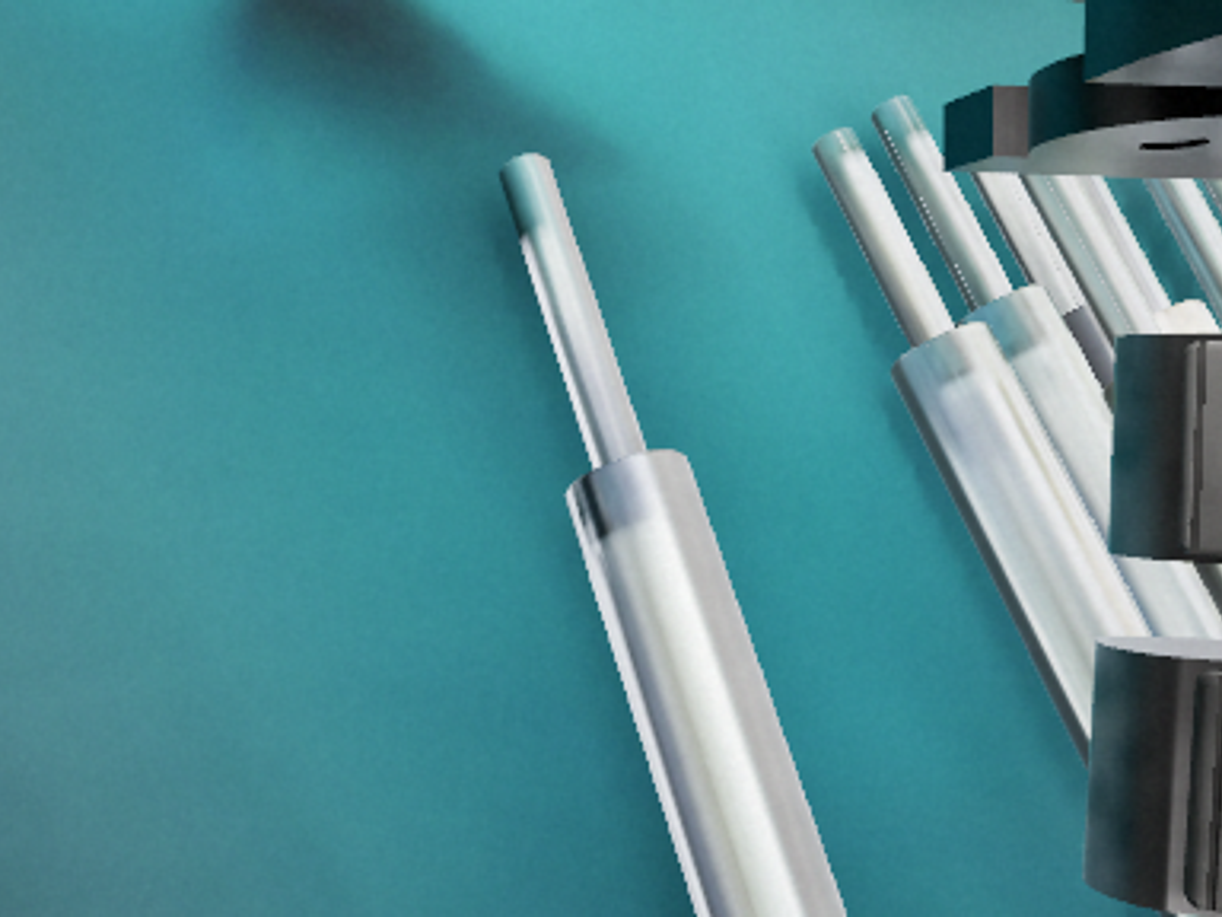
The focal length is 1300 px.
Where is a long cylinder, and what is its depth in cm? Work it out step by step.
Position in the image: (647, 530)
Edges: (588, 568), (709, 526)
Size in the image = sqrt((709 - 588)**2 + (568 - 526)**2) = 128 px
Actual size ~ 1.5 cm
Depth = focal length * actual size / size in the image = 1300 * 1.5 / 128 = 15.2 cm
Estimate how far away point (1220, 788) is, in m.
0.113
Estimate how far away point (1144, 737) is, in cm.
11.6
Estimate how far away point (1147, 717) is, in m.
0.116
